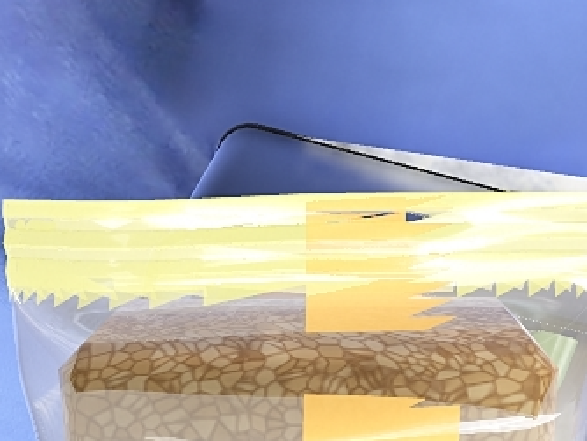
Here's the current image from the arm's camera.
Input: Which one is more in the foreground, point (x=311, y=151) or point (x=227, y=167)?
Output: Point (x=227, y=167).
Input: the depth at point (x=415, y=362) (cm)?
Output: 6.8 cm.
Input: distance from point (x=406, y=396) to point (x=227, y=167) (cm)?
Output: 9.5 cm.
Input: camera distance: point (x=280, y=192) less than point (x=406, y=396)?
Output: Nope.
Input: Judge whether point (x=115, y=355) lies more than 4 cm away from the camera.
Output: Yep.
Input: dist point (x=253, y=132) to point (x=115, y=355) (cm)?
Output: 12.0 cm.
